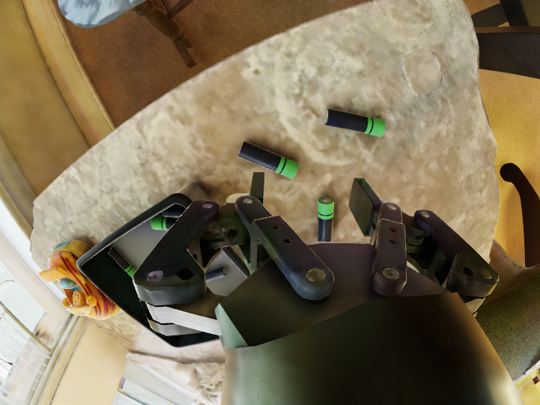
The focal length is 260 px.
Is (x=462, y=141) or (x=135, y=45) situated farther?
(x=135, y=45)

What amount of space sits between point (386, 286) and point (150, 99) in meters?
0.847

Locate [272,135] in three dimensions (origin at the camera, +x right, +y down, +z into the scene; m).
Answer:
(0.002, -0.055, 0.212)

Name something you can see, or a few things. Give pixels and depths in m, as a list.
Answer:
- window blind [49,351]: 0.315 m
- rocking chair [163,19]: 0.385 m
- bundled white cloth [210,389]: 0.361 m
- battery [267,159]: 0.208 m

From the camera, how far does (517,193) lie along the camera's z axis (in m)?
0.864

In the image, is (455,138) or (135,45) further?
(135,45)

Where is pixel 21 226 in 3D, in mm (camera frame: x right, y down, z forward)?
(-453, 46, 328)

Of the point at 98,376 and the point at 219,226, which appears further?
the point at 98,376

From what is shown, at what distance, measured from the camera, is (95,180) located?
0.233 metres

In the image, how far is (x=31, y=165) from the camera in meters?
0.425

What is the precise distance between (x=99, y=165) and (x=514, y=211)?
154.5cm

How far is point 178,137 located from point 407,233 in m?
0.189

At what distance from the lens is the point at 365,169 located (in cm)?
22.5

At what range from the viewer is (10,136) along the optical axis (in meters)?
0.375

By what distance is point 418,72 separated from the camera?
0.591 feet

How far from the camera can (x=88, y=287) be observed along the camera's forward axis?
0.252 m

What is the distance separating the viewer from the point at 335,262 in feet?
0.297

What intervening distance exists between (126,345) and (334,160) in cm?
48.3
